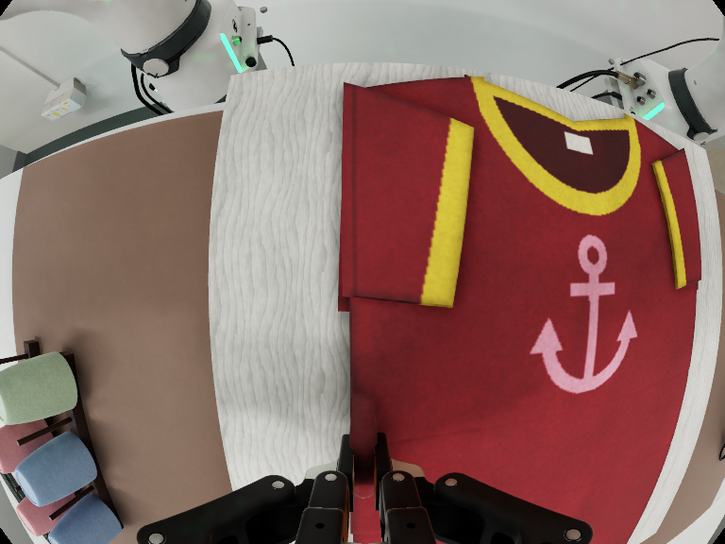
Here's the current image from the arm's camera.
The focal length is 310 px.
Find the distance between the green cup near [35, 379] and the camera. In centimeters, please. approx. 18.0 cm
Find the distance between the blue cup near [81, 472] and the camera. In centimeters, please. approx. 20.6 cm
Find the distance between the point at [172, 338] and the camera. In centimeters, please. approx. 26.0 cm
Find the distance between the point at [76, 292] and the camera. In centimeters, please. approx. 26.3 cm
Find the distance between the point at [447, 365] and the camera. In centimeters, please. approx. 14.5 cm
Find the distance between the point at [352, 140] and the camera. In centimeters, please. approx. 14.7 cm
